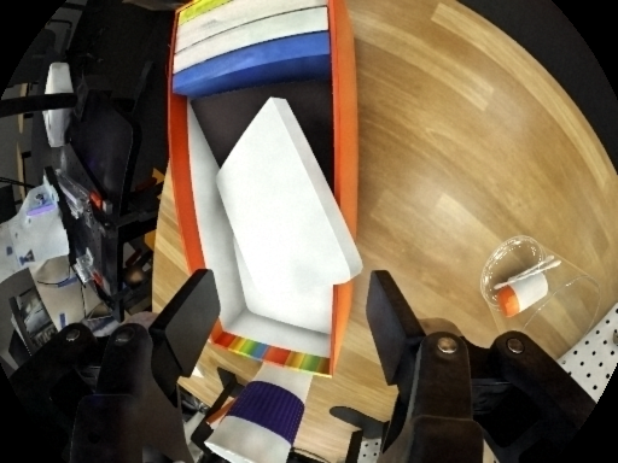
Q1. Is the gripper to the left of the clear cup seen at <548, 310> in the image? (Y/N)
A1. Y

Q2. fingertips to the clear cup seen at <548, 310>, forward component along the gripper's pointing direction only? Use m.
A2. about 0.014 meters

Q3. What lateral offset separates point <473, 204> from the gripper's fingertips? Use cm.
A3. right by 14.8 centimeters

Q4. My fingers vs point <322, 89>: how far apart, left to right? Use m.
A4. right by 0.015 meters

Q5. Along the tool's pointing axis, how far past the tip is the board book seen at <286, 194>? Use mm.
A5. about 30 millimeters

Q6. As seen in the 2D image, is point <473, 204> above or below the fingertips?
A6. above

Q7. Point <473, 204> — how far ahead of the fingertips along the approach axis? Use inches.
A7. about 3.2 inches

